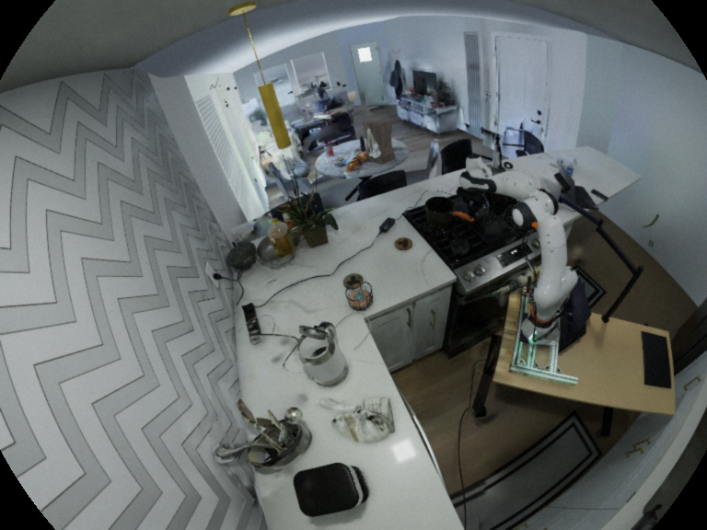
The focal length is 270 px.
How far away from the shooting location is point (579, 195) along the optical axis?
1534 millimetres

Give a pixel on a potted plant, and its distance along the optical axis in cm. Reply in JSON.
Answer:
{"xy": [314, 228], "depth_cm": 154.8}

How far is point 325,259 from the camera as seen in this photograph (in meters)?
1.550

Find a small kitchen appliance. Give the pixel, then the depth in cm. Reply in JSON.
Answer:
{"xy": [328, 498], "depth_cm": 53.4}

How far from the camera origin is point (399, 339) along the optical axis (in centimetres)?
153.1

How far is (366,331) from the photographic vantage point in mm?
1177

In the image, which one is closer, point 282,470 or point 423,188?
point 282,470

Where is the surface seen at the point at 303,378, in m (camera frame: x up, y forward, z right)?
(-0.474, 1.067, -0.209)

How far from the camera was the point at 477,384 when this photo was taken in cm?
170.9

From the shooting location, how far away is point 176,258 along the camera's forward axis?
3.094ft

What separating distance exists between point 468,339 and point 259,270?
1463 mm

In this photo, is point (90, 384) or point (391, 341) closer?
point (90, 384)

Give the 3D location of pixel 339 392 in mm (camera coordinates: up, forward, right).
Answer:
(-501, 1000, -56)

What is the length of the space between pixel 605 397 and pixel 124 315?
190.3cm

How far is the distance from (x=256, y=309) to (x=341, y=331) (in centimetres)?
49.7

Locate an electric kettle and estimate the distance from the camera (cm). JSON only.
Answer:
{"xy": [332, 364], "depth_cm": 92.4}

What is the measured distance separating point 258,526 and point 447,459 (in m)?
1.282

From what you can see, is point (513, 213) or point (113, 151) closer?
point (113, 151)

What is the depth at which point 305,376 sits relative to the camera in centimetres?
107.2

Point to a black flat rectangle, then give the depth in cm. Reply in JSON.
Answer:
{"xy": [651, 344], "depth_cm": 84.4}

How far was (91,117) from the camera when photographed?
0.489 meters
